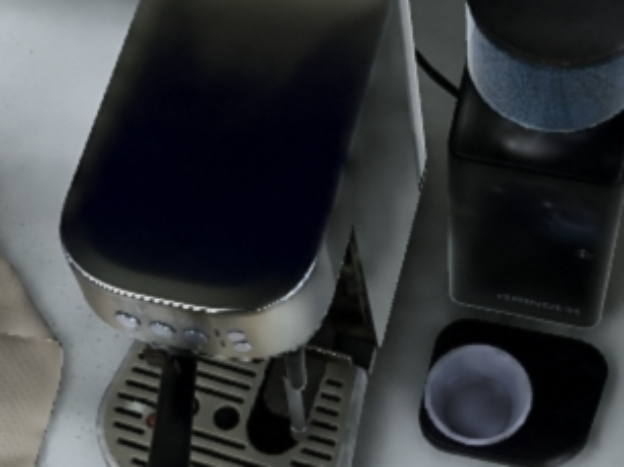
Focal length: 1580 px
From the lens, the silver espresso machine seen at x=299, y=45 is about 97.8 cm away.
The camera sees the black coffee grinder seen at x=517, y=230 at a depth of 108.3 cm.
Of the black portafilter handle seen at x=163, y=465 and the plastic cup seen at x=470, y=405, nearest the camera position is the black portafilter handle.
The estimated depth of the spot at pixel x=578, y=388 from the camera is 116.6 cm.
Relative to the camera, the spot at pixel x=80, y=224 sits at a depth of 93.4 cm.
